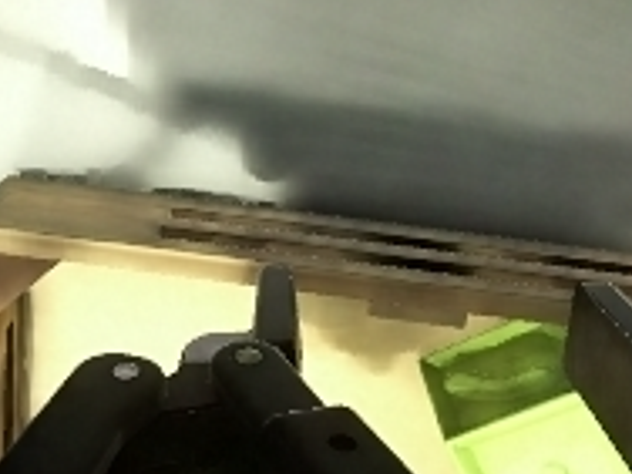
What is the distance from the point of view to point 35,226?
22.9cm

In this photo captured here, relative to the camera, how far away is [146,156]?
0.273 metres

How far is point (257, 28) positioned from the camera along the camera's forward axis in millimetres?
259

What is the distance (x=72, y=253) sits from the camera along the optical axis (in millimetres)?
228

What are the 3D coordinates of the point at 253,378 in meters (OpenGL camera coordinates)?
(-0.010, -0.021, -0.113)

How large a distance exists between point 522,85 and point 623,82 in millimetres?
34

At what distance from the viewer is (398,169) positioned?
0.279 m

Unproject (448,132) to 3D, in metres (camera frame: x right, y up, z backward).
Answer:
(0.046, 0.038, -0.275)

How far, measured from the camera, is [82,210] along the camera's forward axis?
24.9 centimetres

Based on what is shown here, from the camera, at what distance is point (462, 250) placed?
275 millimetres

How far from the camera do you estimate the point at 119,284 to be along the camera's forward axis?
0.933ft

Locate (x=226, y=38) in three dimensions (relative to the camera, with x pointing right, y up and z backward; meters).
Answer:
(-0.032, 0.070, -0.260)

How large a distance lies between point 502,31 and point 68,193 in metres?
0.161

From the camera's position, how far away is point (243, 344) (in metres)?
0.121

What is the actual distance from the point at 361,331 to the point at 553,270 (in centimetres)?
7.4
